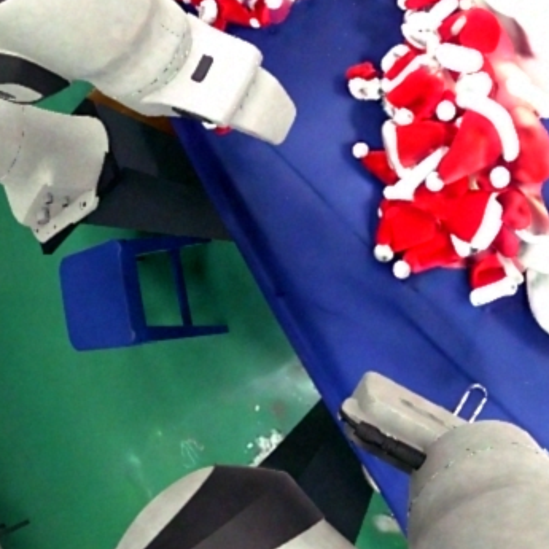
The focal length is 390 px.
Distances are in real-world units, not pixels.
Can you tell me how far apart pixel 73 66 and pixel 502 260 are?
0.373m

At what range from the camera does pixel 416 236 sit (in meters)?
0.344

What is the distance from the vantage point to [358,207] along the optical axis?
1.285ft

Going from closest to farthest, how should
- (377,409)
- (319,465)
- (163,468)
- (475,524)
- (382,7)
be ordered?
(475,524), (377,409), (382,7), (319,465), (163,468)

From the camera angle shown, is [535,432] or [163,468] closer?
[535,432]

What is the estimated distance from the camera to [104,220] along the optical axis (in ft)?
2.022

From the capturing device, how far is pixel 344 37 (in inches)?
15.33

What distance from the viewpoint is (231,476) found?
14.7 centimetres

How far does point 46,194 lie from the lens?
47.3 cm

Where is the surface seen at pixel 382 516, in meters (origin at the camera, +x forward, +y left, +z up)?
(1.059, -0.335, -0.778)

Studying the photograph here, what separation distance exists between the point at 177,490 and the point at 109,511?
1902mm

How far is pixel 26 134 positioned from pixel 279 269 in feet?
1.165

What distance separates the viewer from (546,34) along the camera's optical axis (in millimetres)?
233

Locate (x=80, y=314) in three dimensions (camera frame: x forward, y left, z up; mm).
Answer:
(965, 520, -114)

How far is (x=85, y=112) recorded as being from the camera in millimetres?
531

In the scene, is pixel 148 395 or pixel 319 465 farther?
pixel 148 395

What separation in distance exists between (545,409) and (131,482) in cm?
163.1

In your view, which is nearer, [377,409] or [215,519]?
[215,519]

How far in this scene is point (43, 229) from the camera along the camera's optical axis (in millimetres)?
565

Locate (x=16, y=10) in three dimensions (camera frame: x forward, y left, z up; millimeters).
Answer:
(134, 132, 128)

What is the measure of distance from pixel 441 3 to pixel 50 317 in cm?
185.7

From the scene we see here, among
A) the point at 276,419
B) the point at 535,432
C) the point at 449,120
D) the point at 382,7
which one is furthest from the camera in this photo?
the point at 276,419

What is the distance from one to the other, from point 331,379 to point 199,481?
27.8 centimetres
